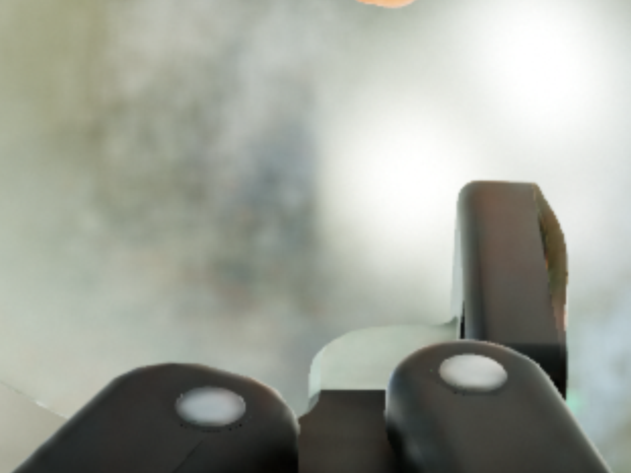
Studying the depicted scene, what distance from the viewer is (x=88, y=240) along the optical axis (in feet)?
0.779

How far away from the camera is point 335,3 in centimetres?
23.4

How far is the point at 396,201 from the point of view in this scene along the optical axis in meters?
0.240

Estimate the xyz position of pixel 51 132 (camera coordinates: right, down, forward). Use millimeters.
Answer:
(-34, -13, 234)

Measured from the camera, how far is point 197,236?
9.51 inches

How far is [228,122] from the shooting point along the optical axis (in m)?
0.240

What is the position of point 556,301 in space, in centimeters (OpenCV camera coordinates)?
(1.9, 0.5, 14.4)

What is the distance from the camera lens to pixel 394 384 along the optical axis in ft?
0.419

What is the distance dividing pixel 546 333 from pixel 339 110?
0.105 m

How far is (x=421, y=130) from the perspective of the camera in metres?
0.237

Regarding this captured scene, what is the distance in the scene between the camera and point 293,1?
23.4cm

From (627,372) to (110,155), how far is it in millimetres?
72

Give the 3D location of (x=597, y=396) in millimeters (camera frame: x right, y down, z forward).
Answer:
(34, 20, 222)

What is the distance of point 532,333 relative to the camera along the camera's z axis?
0.139 meters
